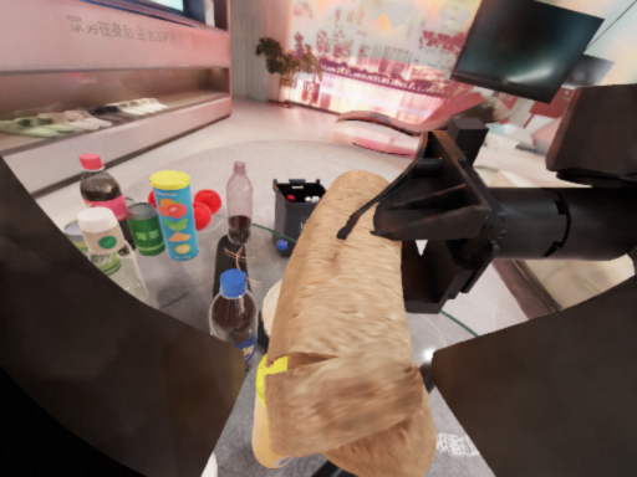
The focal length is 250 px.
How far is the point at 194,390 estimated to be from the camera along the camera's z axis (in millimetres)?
62

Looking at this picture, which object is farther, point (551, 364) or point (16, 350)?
point (551, 364)

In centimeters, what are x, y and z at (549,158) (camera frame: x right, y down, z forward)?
(16.9, -5.9, 18.2)

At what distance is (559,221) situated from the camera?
167mm

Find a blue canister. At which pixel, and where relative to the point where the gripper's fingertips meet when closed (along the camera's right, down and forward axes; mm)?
(181, 235), offset (-313, -57, 453)

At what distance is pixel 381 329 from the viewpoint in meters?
0.10

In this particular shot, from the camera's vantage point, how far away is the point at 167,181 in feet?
1.60

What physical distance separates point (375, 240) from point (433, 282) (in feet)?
0.30

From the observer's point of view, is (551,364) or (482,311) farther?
(482,311)

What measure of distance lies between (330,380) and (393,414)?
0.03m

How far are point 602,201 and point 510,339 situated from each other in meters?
0.19

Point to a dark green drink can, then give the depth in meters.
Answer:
(144,215), 0.525 meters

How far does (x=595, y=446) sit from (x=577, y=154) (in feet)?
0.62

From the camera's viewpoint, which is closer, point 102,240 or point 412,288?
point 412,288

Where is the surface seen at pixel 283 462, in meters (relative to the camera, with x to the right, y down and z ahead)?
(-0.046, 0.291, 0.323)

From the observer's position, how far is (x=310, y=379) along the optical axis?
0.09 metres

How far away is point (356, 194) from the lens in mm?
169

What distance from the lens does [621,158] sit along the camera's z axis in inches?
5.81

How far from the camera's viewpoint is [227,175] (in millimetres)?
1848

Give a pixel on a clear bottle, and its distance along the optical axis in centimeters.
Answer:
(241, 208), 60.1 centimeters
